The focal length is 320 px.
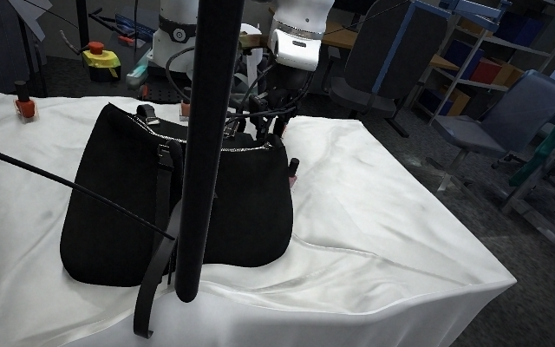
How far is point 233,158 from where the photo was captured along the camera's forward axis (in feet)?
1.33

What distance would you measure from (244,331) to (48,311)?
230mm

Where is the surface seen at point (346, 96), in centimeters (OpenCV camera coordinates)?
(46.5, -51.8, 213.5)

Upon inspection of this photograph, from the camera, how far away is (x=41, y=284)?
38.5cm

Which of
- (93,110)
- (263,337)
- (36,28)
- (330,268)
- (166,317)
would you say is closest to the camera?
(166,317)

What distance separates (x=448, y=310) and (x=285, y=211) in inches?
14.71

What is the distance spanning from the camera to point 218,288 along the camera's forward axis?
15.62 inches

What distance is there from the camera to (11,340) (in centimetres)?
32.6

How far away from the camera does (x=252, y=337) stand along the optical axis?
424 mm

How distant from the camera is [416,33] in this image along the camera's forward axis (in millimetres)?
1766

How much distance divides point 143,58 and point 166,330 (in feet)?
3.15

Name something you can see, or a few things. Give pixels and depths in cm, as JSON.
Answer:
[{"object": "chair", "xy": [463, 132], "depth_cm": 211.1}, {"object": "emergency stop button", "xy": [101, 66], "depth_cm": 93.5}, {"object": "orange red nail polish", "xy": [23, 112], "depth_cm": 59.5}]

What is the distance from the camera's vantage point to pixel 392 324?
1.691ft

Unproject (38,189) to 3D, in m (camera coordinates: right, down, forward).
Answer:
(-0.378, 0.025, 0.501)

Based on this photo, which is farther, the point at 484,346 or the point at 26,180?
the point at 484,346

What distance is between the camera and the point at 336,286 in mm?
481

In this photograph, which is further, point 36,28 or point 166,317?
point 36,28

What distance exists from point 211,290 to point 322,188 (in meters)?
0.36
